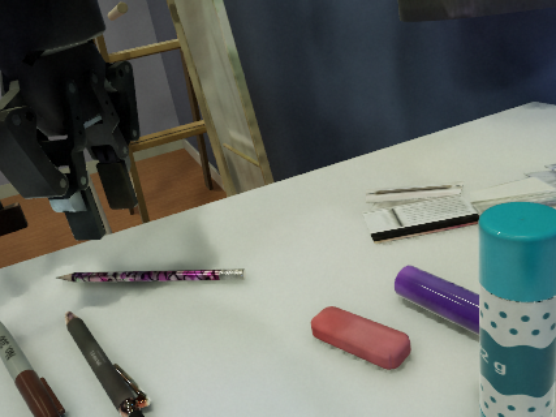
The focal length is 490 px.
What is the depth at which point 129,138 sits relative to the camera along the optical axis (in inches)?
14.56

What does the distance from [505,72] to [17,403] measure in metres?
0.640

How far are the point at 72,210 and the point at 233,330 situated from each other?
0.128 metres

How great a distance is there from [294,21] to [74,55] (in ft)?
3.099

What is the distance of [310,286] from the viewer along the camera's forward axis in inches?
13.18

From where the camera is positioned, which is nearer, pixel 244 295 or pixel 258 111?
pixel 244 295

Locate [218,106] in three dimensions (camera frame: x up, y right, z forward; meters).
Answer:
(0.265, -0.155, 1.278)

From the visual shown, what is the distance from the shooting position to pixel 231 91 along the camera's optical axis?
109.4 centimetres

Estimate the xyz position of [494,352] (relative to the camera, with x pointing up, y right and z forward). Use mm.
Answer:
(-52, 79, 181)

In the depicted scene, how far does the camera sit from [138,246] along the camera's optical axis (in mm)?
436

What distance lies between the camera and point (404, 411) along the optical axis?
0.754ft

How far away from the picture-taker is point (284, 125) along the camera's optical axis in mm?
1461

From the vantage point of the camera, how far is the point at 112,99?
1.237 feet

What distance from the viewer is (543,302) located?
16.4 centimetres

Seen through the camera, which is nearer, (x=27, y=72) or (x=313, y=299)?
(x=27, y=72)

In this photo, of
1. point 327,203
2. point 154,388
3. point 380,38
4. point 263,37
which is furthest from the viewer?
point 263,37

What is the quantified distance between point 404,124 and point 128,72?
2.047 ft
